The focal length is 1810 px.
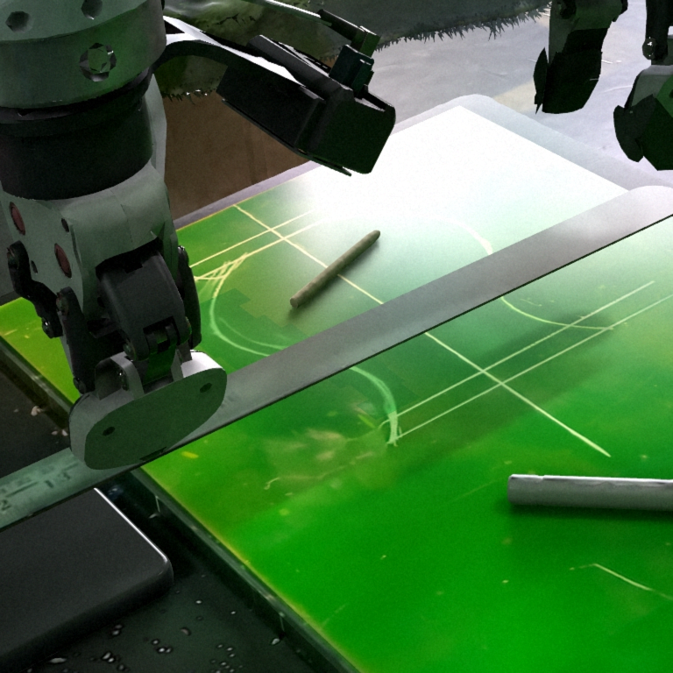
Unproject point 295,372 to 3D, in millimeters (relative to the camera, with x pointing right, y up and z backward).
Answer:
(-16, -14, -720)

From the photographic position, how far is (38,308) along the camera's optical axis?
671mm

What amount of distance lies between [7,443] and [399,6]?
0.646 meters

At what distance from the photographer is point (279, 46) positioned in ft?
2.263

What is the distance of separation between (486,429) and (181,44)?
228mm

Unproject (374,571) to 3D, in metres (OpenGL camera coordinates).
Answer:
(0.015, -0.091, -0.698)

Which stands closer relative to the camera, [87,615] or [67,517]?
[87,615]

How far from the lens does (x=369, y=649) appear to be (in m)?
0.663

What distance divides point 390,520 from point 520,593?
0.069 meters

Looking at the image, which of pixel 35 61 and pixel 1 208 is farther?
pixel 1 208

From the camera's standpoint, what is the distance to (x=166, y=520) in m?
0.754

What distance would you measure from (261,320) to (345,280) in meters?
0.049

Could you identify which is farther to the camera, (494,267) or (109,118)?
(494,267)

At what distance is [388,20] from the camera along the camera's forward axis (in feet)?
4.441

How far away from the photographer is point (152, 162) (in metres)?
1.111

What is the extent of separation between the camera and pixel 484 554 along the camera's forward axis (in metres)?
0.699

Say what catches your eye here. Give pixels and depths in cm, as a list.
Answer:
- ruler [262, 376]: 72.1 cm

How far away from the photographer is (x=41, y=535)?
0.737 meters
